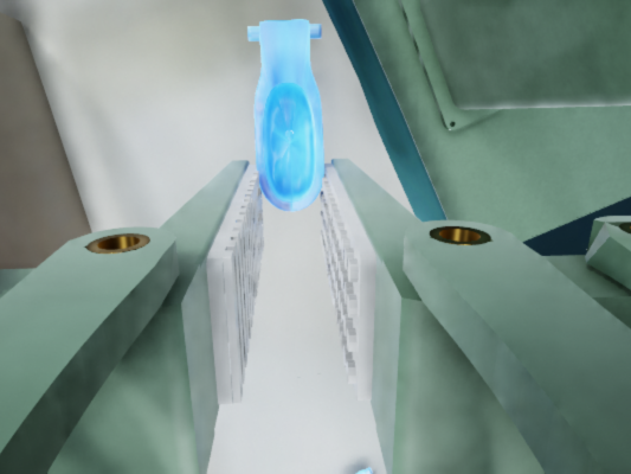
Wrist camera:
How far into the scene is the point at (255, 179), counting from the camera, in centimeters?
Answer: 10.4
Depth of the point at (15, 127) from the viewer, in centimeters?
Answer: 16.6
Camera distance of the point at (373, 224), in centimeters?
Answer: 6.9
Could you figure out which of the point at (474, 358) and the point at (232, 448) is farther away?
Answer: point at (232, 448)
